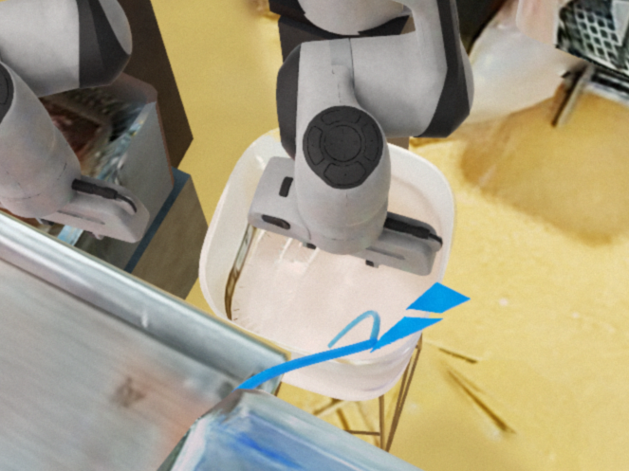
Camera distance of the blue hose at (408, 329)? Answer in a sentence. The camera is separated from the blue hose at (408, 329) by 1.26 metres.
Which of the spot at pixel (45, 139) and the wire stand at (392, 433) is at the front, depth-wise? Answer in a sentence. Between the spot at pixel (45, 139) and the wire stand at (392, 433), the one more in the foreground is the spot at pixel (45, 139).
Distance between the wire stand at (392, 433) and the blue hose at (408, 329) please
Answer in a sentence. The wire stand at (392, 433) and the blue hose at (408, 329) sit about 0.71 metres from each other.
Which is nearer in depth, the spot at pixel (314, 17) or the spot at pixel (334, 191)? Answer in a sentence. Between the spot at pixel (314, 17) and the spot at pixel (334, 191), the one closer to the camera is the spot at pixel (334, 191).
